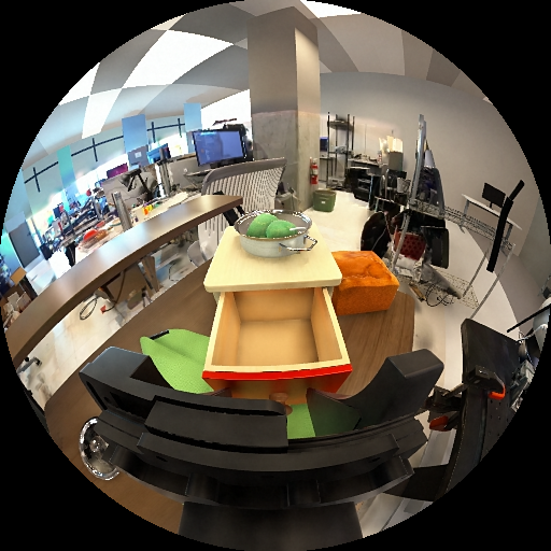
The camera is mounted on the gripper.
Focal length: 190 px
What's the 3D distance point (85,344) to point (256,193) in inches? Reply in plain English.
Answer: I'd say 65.8 in.
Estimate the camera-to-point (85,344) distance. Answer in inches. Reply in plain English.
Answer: 35.0 in.
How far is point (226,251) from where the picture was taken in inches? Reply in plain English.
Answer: Roughly 9.4 in.
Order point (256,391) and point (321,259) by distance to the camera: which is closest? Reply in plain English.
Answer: The nearer one is point (256,391).
